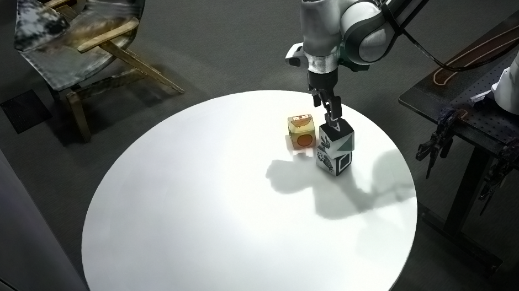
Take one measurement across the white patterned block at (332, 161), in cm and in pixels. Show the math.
True size ≈ 10.5 cm
Edges: (316, 158), (349, 164)
Size in pixels = √((349 - 316)² + (164 - 158)²) = 34 px
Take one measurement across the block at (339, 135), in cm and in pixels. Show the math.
True size ≈ 10.4 cm
Edges: (319, 135), (354, 135)
Size in pixels = 354 - 319 = 35 px
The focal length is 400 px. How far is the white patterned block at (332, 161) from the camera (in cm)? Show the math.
Depth = focal length · true size / size in pixels = 400 · 10.5 / 34 = 123.5 cm
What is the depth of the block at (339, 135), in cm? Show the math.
Depth = focal length · true size / size in pixels = 400 · 10.4 / 35 = 118.9 cm
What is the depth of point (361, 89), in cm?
263.7
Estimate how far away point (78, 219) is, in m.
2.145
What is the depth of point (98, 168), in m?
2.376
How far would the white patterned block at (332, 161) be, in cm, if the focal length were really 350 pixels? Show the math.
Depth = focal length · true size / size in pixels = 350 · 10.5 / 34 = 108.1 cm
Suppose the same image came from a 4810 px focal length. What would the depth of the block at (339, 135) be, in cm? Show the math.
Depth = focal length · true size / size in pixels = 4810 · 10.4 / 35 = 1429.3 cm
